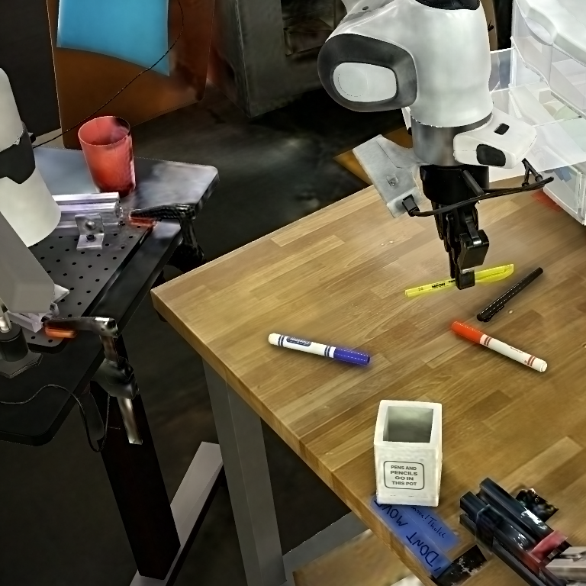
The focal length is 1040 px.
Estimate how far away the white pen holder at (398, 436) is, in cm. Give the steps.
Actual size ≈ 11.5 cm
Edge pixels: (407, 401), (407, 504)
Apparent size = 504 − 401 = 103 px
Distance from the camera = focal length × actual size ÷ apparent size = 1040 × 11.5 ÷ 103 = 116.1 cm
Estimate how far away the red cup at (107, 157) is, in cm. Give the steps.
Actual size ≈ 7.0 cm
Edge pixels: (85, 159), (132, 155)
Apparent size = √((132 − 85)² + (159 − 155)²) = 47 px
Distance from the camera = focal length × actual size ÷ apparent size = 1040 × 7.0 ÷ 47 = 154.9 cm
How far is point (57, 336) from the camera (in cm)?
134.8
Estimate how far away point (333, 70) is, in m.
1.069
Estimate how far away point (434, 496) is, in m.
1.130
